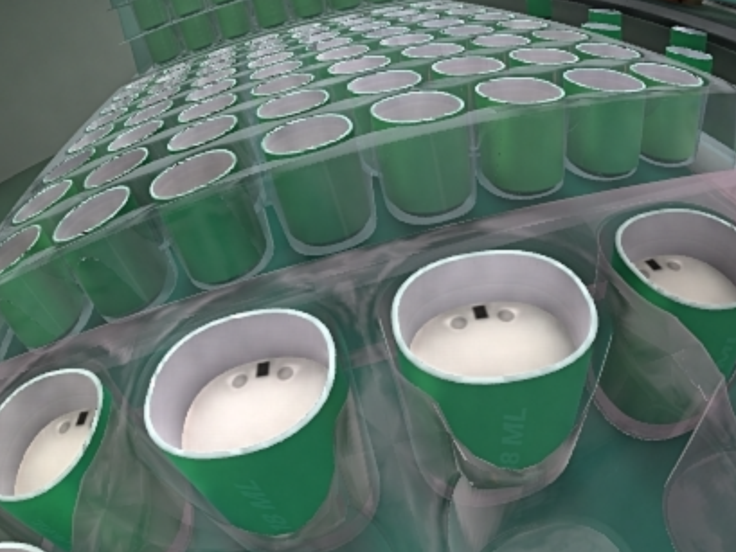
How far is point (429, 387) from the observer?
0.064 m

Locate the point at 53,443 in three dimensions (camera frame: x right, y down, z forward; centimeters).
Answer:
(-6.2, 3.1, 7.6)

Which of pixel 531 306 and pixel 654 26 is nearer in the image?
pixel 531 306

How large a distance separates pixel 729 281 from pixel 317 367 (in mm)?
83

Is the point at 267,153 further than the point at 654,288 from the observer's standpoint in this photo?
Yes

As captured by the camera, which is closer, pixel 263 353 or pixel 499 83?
pixel 263 353

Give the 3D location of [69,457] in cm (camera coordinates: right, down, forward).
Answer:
(-5.6, 3.2, 7.3)

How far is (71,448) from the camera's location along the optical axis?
0.074 meters

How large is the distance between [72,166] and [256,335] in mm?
195

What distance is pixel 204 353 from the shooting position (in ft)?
0.260

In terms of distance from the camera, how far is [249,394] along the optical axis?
78mm

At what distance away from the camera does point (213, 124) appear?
185 mm

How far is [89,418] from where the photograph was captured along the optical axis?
80mm

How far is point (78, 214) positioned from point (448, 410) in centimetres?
14.3

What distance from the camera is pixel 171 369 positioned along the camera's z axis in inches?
2.93

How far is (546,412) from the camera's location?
0.064 meters

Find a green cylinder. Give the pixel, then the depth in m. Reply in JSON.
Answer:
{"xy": [504, 90], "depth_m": 0.161}

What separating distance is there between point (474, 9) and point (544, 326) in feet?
1.067
